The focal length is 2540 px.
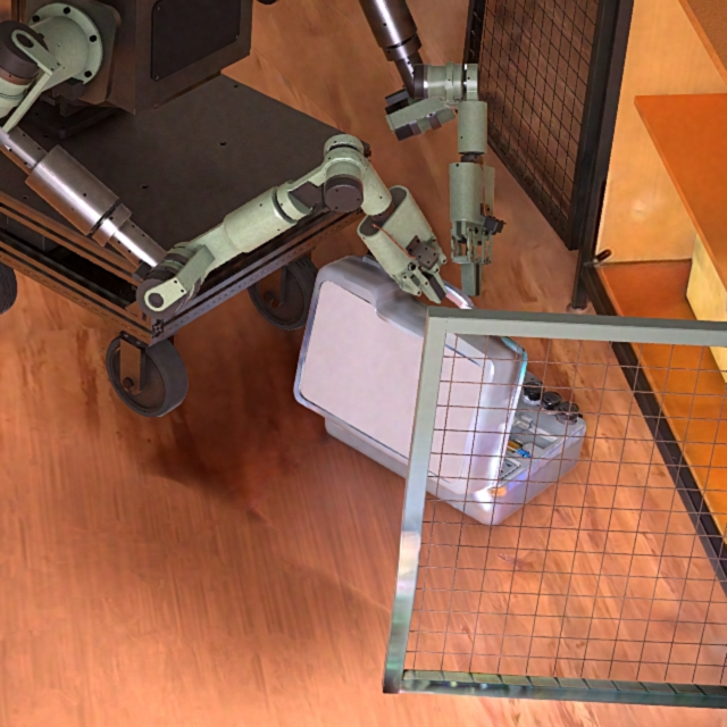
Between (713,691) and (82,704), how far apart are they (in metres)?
0.894

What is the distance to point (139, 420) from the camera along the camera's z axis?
417.5 cm

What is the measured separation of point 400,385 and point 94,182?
22.70 inches

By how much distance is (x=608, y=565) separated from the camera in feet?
12.977

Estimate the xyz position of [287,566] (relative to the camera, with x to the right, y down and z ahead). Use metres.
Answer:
(-0.116, 0.312, 3.904)

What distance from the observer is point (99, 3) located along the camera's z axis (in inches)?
149.23

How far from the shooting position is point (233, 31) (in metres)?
4.033

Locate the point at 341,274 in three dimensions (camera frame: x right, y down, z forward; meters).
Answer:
(-0.034, -0.138, 3.927)

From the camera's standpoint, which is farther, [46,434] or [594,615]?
[46,434]

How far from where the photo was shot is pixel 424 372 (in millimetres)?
3162

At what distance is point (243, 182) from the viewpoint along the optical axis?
408.3 cm

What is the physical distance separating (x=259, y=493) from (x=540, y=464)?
448 millimetres

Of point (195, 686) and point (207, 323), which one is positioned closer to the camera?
point (195, 686)

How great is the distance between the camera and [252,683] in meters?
3.687

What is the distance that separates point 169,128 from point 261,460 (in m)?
0.574

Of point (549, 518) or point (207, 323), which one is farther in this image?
point (207, 323)

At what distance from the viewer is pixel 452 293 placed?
12.728 feet
